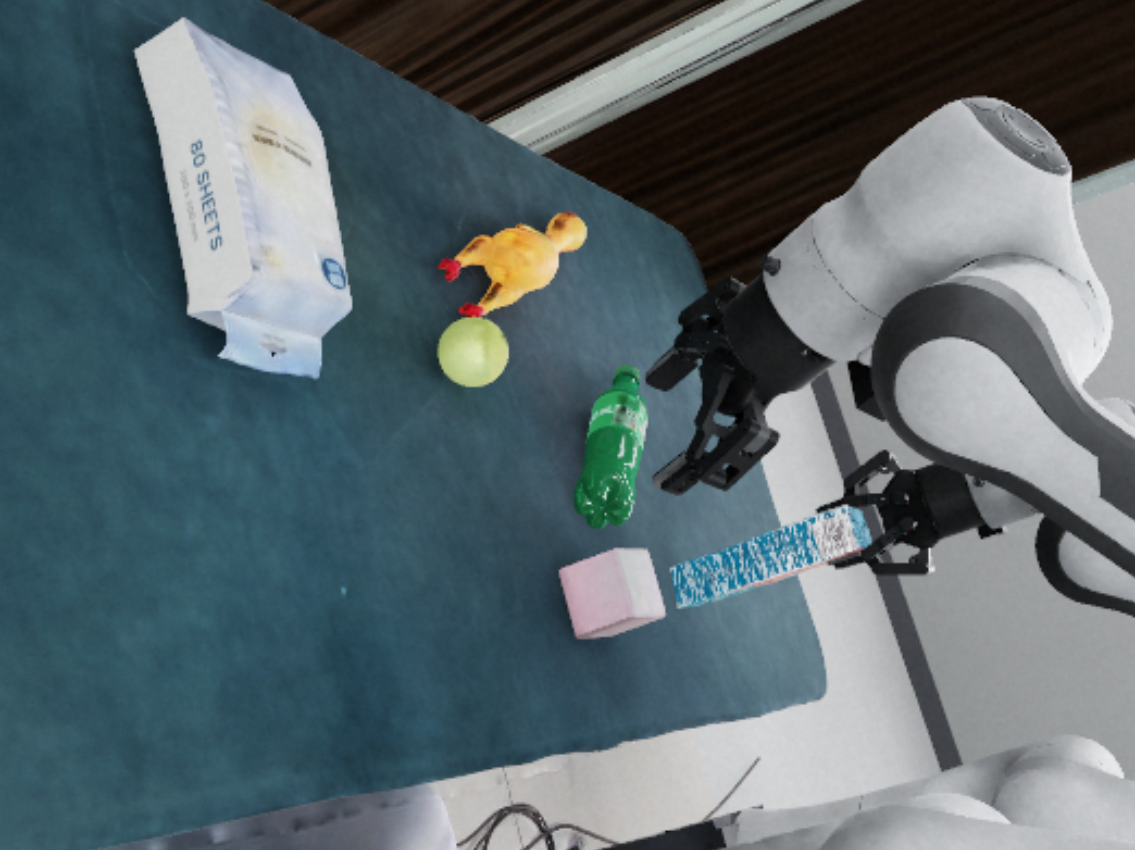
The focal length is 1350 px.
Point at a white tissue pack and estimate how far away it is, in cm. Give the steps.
Position in the image: (272, 251)
Endpoints: (217, 37), (285, 373)
Span in the image = √((285 − 217)² + (373 − 37)²) = 343 px
Actual span ≈ 26.9 cm
Distance from the camera = focal length × actual span ÷ span in the image = 1350 × 26.9 ÷ 343 = 105.9 cm
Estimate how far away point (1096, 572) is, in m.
1.19
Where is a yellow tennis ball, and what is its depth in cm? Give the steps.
Position in the image: (477, 340)
Endpoints: (439, 352), (508, 352)
Span in the image = 508 − 439 = 69 px
Actual span ≈ 6.4 cm
Distance from the camera = focal length × actual span ÷ span in the image = 1350 × 6.4 ÷ 69 = 125.2 cm
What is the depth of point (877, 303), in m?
0.80
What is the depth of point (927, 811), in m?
0.85
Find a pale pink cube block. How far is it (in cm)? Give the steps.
Position in the image: (629, 592)
Endpoints: (567, 607), (656, 577)
Span in the image = √((656 − 567)² + (607 − 577)²) = 94 px
Actual span ≈ 9.5 cm
Distance from the camera = focal length × actual span ÷ span in the image = 1350 × 9.5 ÷ 94 = 136.4 cm
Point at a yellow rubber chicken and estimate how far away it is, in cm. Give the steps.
Position in the image: (520, 248)
Endpoints: (505, 230), (532, 290)
Span in the image = √((532 − 505)² + (290 − 230)²) = 66 px
Actual span ≈ 7.1 cm
Distance from the camera = focal length × actual span ÷ span in the image = 1350 × 7.1 ÷ 66 = 145.2 cm
